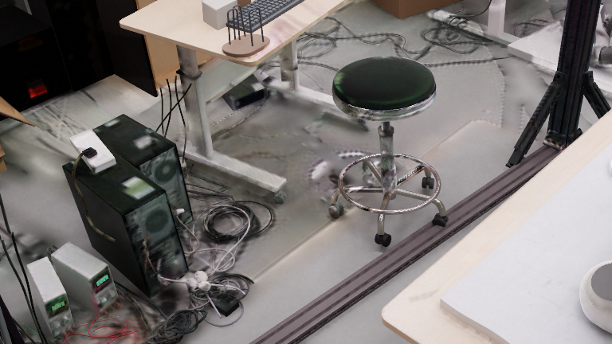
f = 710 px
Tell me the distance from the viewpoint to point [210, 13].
Measured from the camera, point [210, 13] is 2.34 meters away.
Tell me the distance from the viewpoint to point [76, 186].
Measured from the camera, point [76, 186] is 2.18 meters away.
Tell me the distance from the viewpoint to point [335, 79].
Measured from the camera, point [335, 79] is 2.27 meters away.
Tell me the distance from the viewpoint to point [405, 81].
Measured from the camera, point [405, 81] is 2.19 meters away.
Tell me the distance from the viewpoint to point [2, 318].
Measured from the camera, point [2, 318] is 0.63 meters away.
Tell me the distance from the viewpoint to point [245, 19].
Measured from the camera, point [245, 19] is 2.34 meters away.
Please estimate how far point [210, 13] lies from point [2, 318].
As the crow flies, point [210, 13] to point [2, 318] is 1.83 meters.
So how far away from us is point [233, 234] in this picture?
In this image, the depth of point [233, 234] is roughly 2.44 meters.
